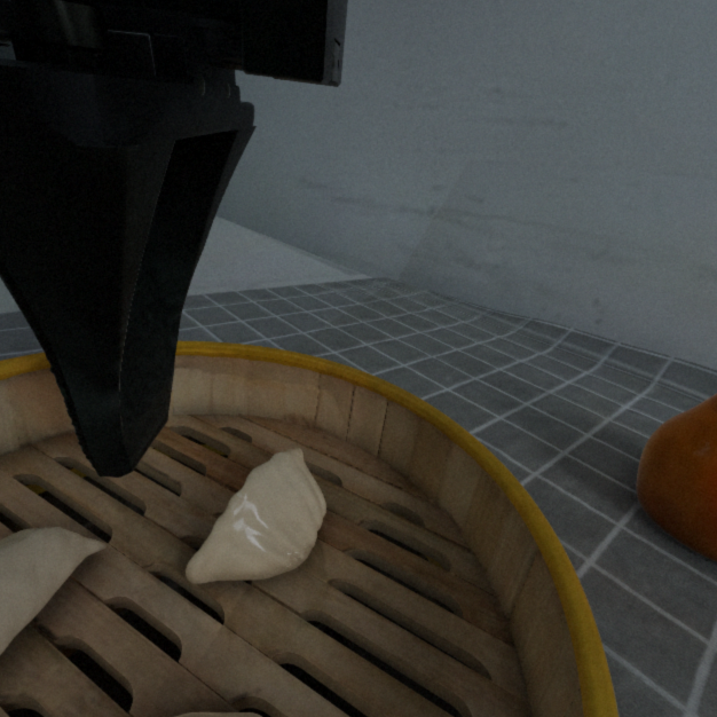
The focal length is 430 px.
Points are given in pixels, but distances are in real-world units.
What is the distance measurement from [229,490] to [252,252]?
59.9 cm

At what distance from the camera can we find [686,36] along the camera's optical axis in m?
0.365

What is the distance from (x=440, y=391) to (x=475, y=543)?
186mm

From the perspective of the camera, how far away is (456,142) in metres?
0.543

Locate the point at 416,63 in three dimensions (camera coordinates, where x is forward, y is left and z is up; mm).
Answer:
(565, -75, 384)

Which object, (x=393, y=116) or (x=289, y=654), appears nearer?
(x=289, y=654)

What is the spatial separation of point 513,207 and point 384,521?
1.456ft

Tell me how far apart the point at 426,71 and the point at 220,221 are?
554mm

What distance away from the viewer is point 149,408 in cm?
9.1

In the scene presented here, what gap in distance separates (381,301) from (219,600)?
43.0 centimetres

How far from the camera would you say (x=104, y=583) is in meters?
0.131

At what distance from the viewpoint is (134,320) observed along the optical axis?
0.081m

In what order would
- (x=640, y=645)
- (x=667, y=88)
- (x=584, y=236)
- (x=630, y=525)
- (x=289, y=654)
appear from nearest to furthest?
1. (x=289, y=654)
2. (x=640, y=645)
3. (x=630, y=525)
4. (x=667, y=88)
5. (x=584, y=236)

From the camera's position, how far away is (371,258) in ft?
2.268

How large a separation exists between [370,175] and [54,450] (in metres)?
0.593

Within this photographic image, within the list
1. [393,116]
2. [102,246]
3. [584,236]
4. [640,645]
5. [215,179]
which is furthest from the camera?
[393,116]

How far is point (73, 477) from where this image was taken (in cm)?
16.9

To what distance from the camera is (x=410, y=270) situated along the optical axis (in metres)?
0.636

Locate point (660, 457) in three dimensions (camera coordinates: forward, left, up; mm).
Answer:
(218, -150, -49)

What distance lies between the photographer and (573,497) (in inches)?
9.55

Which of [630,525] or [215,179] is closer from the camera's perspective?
[215,179]

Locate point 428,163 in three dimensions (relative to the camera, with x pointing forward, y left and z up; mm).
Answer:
(578, -93, 260)

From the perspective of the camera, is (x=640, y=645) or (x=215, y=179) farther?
(x=640, y=645)
